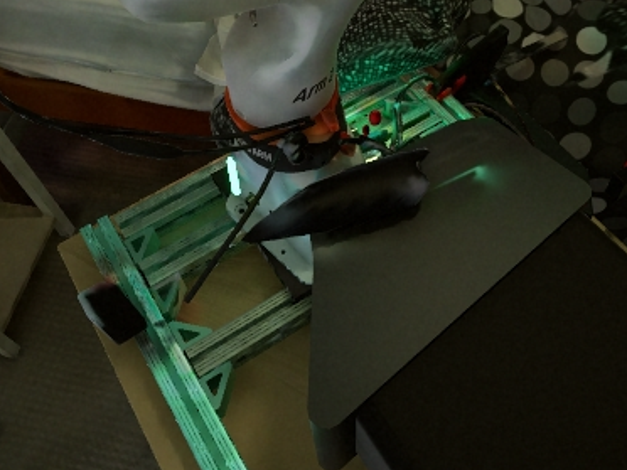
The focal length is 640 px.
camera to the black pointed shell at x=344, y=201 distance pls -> Roughly 546 millimetres from the viewpoint.
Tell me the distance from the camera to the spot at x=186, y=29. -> Approximately 1057 millimetres.
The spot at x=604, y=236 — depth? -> Close to 567 millimetres.
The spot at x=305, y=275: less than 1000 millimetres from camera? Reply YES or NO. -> YES.
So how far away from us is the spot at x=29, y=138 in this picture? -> 1832 millimetres.
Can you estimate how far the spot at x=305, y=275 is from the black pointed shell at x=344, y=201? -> Close to 185 millimetres.
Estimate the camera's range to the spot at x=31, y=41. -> It's 1178 millimetres away.
